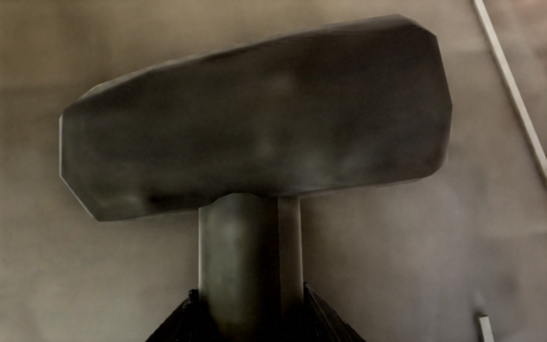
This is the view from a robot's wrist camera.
Counting only the direction the gripper points, the white strip at pixel (540, 159) is ahead of the jaw tips by 3.3 centimetres.
In its own frame, the gripper should go toward the white strip at pixel (540, 159) by 11.2 centimetres right and 3.2 centimetres up.
